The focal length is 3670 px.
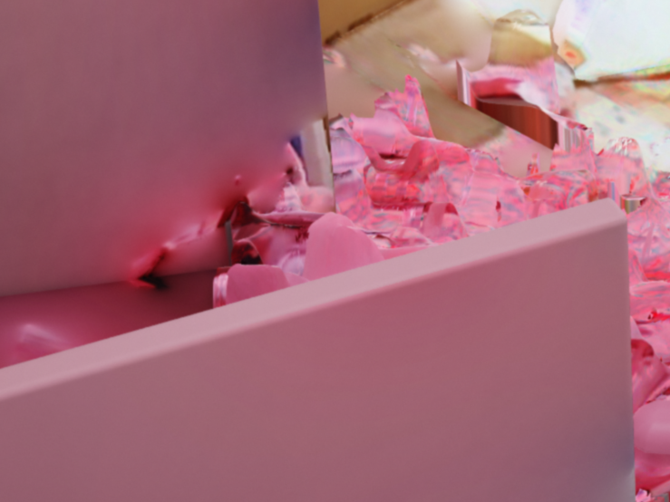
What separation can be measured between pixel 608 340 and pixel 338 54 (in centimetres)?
124.5

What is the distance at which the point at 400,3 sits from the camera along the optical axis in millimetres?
4250

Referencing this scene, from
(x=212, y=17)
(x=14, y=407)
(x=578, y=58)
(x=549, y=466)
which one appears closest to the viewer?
(x=14, y=407)

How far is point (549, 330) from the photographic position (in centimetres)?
295.2

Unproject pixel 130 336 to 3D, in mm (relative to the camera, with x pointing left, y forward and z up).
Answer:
(159, 2835, -66)

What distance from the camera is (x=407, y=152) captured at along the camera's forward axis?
12.772ft

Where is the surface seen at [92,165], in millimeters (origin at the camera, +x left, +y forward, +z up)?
(240, 3633, 85)

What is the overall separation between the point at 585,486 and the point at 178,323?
1.371 feet

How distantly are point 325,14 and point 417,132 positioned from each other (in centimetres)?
26.5

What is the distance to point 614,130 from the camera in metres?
4.007

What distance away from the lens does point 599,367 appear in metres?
2.993

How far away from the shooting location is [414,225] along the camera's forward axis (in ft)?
12.473

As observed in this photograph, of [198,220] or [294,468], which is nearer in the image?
[294,468]

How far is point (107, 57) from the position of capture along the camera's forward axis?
3570 millimetres

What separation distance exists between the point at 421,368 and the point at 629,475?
249mm

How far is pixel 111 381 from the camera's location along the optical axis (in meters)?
2.819

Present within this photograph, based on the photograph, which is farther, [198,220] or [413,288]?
[198,220]

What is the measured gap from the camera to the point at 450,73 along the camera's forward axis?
412.2 cm

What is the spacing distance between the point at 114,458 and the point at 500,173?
1.082m

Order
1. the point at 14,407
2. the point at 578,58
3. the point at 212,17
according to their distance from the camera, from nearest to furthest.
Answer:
the point at 14,407 → the point at 212,17 → the point at 578,58

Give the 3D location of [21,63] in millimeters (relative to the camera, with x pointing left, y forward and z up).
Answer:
(303, 3538, 181)

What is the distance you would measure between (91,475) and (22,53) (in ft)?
2.532

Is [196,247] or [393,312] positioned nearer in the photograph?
[393,312]
